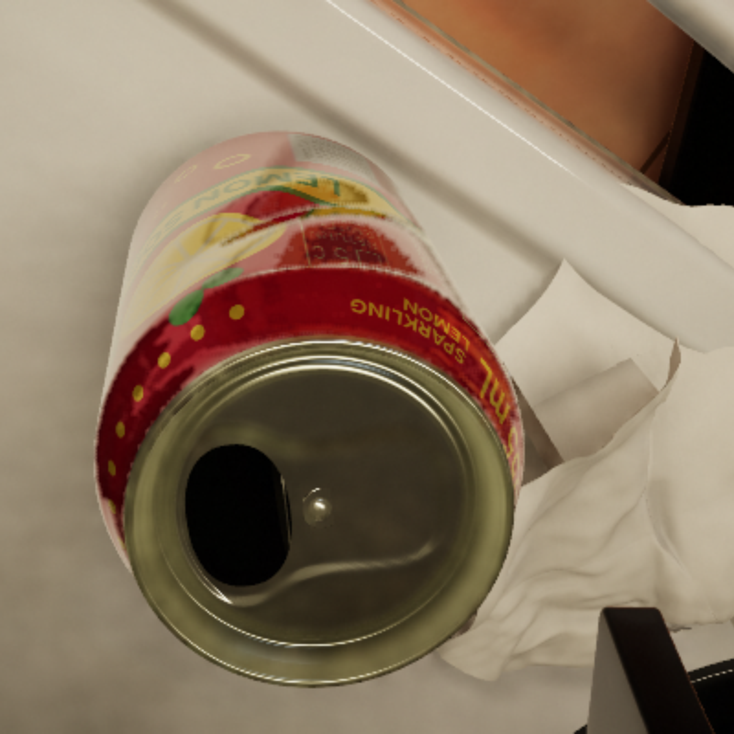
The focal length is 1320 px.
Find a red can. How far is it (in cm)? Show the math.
Position in the image: (292, 443)
Endpoints: (106, 375), (524, 451)
Span in pixels = sqrt((524 - 106)**2 + (451 - 375)**2) = 425 px
Physical span ~ 6.3 cm
Distance = focal length * physical span / span in pixels = 1320 * 6.3 / 425 = 19.6 cm
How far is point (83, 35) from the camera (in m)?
0.277
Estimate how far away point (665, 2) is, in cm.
34.9
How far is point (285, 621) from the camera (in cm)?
19.6
